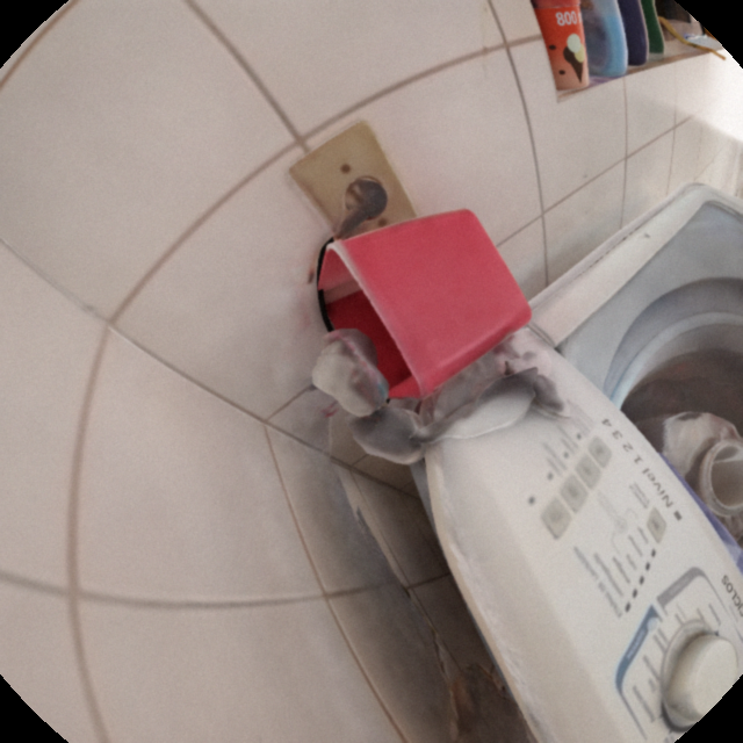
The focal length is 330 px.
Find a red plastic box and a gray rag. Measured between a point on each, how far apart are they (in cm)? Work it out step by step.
Red plastic box: pixel (463, 294), depth: about 20.7 cm
Gray rag: pixel (355, 384), depth: about 21.6 cm
Gap across the image: about 9.2 cm
Depth gap = 21.6 - 20.7 = 0.9 cm
Total distance = sqrt(gap across the image^2 + depth gap^2) = sqrt(9.2^2 + 0.9^2) = 9.2 cm
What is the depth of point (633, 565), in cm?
12.3
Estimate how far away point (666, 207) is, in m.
0.28
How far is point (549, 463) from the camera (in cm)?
17.5
